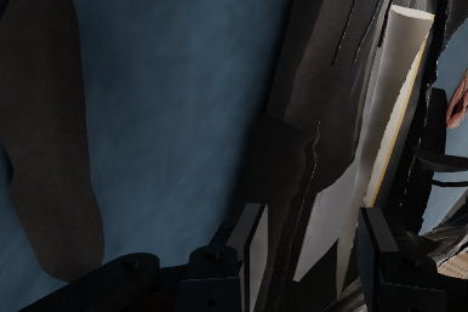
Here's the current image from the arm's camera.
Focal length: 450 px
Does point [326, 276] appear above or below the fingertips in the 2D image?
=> below
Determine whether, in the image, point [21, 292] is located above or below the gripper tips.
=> below
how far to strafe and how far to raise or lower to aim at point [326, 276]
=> 12 mm right; 152 mm down
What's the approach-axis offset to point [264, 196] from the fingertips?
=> 97 mm
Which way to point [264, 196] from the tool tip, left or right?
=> left
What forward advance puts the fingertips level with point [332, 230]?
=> 200 mm
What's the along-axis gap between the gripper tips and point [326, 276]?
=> 258 mm
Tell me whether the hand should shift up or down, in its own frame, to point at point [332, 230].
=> down
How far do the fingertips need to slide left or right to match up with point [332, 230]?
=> 15 mm right
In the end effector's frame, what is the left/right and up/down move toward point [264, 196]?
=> 27 mm left; 18 mm down
